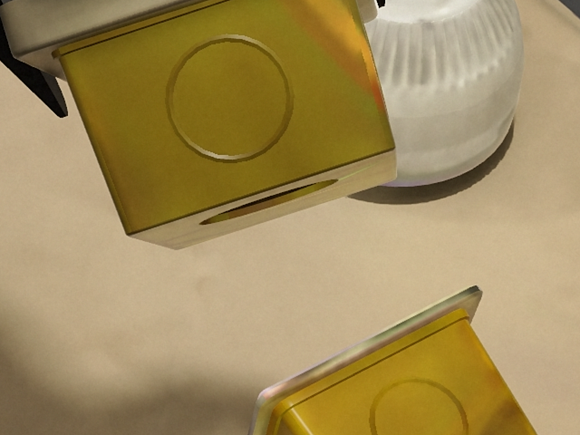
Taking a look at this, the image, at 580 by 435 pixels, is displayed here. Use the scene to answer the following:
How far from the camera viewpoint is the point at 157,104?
1.338 ft

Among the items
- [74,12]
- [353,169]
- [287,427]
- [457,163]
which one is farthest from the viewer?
[457,163]

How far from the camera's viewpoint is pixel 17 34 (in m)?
0.402

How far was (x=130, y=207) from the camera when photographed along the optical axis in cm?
40.9

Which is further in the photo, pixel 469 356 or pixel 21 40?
pixel 469 356

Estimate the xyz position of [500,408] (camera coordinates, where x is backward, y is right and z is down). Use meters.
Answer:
(-0.522, 0.054, 0.049)

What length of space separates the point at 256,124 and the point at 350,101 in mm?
19

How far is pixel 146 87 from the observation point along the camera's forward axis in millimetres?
408

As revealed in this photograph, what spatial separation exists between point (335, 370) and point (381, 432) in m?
0.020

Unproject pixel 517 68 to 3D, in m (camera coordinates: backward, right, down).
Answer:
(-0.682, 0.077, -0.050)

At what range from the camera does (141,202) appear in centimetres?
40.9

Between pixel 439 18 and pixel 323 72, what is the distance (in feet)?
0.821

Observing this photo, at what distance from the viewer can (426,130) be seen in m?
0.665

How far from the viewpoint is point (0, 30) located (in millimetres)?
418

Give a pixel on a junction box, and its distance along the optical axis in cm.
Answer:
[162, 75], 40.8 cm

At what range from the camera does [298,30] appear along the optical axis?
406 mm

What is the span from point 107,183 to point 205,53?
33mm

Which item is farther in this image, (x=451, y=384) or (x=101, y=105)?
(x=451, y=384)
